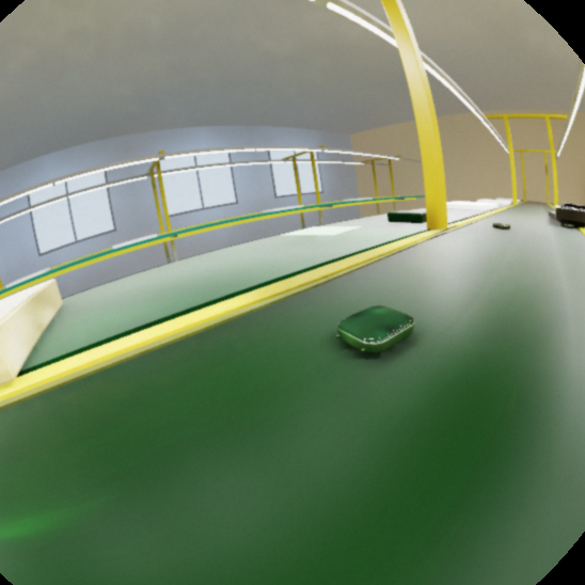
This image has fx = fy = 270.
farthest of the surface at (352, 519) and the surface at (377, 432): surface at (377, 432)
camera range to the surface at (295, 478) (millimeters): 86
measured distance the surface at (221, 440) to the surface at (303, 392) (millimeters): 50
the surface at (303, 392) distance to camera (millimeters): 136
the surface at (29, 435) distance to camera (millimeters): 93
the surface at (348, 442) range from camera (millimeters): 100
